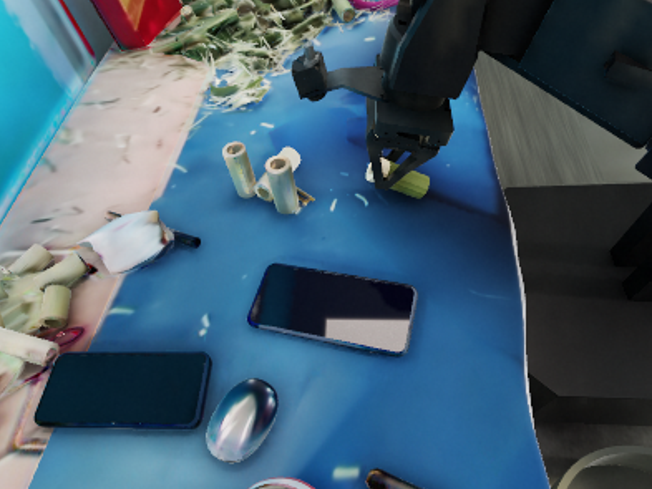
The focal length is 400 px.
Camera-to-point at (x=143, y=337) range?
379 millimetres
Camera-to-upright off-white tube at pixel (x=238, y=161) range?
447 millimetres
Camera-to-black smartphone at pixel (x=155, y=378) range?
337 millimetres
